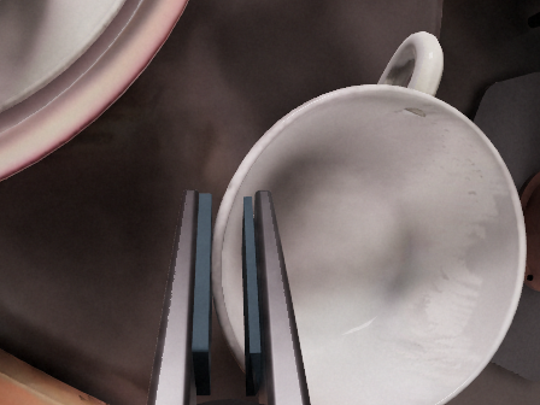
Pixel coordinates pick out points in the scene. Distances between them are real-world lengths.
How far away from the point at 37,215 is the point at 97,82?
3.15 inches

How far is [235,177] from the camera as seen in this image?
0.387 feet

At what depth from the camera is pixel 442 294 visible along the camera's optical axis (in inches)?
6.44

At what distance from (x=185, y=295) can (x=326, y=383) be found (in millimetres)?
69

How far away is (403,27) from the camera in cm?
21.5

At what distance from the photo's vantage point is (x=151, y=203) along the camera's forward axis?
0.184 m

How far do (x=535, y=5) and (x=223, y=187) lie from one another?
871 mm

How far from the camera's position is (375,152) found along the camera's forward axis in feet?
0.552

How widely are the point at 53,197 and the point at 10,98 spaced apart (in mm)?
65

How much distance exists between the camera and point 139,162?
0.600 feet

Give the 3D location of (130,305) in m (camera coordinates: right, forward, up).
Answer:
(-0.051, 0.183, -0.039)

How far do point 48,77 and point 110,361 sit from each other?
11.1 centimetres

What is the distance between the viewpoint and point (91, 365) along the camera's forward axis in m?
0.178

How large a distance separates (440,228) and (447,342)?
1.57 inches

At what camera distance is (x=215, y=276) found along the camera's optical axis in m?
0.116

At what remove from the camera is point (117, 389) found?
18.1cm

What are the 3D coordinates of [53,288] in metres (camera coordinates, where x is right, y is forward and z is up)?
(-0.078, 0.174, -0.033)

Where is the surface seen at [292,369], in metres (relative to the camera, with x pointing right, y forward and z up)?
(0.004, 0.088, -0.030)
